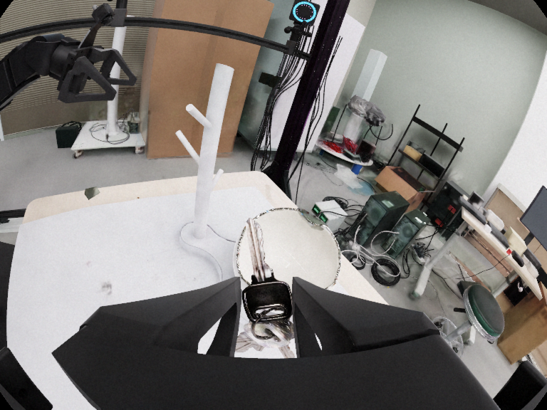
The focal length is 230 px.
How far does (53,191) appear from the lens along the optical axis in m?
0.95

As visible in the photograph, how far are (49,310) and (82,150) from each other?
65.27 inches

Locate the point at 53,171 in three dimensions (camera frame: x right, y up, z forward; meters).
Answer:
(-1.547, 0.233, 1.065)

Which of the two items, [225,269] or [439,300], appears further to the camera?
[439,300]

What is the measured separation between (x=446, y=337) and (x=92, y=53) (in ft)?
5.36

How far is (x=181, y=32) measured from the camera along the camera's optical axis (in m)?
1.05

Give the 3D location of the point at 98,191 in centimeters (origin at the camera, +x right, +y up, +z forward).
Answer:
(-35.9, 2.7, 37.3)

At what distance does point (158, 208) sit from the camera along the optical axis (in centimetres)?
37.2

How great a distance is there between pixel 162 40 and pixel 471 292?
213.8 cm

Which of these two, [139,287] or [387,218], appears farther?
[387,218]

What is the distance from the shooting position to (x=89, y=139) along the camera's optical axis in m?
1.32

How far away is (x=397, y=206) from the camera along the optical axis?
135.9 centimetres

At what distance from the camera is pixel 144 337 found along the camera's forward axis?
2.9 cm

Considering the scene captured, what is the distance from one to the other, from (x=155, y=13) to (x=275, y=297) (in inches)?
73.45

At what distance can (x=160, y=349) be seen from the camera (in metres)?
0.03

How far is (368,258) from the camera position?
136.5 centimetres
